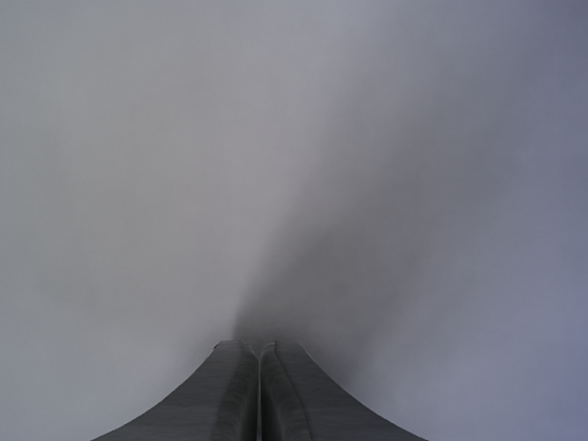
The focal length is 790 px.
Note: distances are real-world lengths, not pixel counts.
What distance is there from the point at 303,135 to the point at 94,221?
0.035 meters

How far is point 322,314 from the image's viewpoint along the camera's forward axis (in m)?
0.124

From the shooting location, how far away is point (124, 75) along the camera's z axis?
0.389 ft

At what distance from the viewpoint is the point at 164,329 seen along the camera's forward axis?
0.406 ft

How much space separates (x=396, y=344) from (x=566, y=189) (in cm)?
3.5

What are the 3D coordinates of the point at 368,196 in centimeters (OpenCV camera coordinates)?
(1.1, -0.4, 12.2)

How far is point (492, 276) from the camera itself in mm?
124

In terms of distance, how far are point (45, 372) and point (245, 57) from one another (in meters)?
0.059

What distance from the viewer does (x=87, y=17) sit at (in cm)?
11.7

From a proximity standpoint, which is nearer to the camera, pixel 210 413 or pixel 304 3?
pixel 210 413

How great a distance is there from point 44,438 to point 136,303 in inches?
1.06

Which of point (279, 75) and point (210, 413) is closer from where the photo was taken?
point (210, 413)

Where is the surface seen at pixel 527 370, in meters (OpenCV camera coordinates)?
(0.037, 0.024, 0.126)

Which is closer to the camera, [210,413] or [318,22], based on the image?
[210,413]

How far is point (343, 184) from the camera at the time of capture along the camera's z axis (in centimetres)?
12.2

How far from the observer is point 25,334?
4.85 inches

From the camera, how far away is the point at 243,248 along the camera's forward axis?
123 mm

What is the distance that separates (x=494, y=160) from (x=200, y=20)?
0.049 m

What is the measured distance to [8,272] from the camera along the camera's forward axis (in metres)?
0.122

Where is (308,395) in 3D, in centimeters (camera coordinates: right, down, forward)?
(0.2, 2.0, 9.2)
